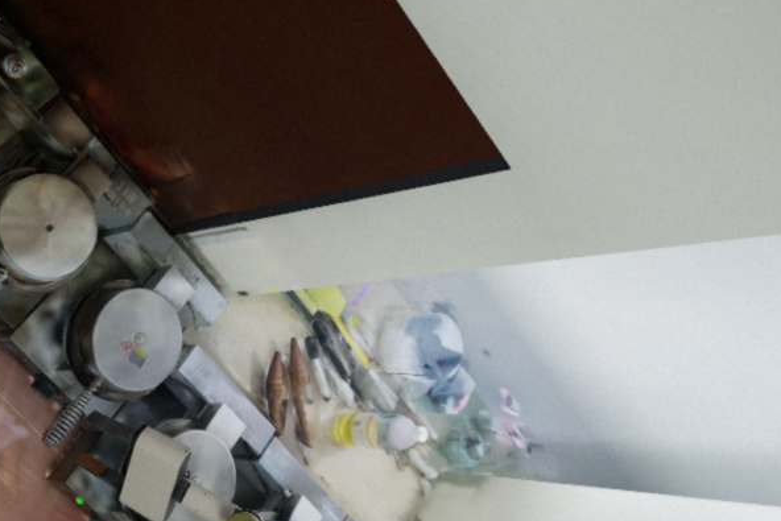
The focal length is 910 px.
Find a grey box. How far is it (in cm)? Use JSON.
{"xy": [377, 393], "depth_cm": 204.0}
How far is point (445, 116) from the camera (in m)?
1.18
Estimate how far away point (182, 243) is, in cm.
181.2
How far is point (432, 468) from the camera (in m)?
2.15
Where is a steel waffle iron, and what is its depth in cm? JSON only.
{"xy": [137, 305], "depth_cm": 158.0}
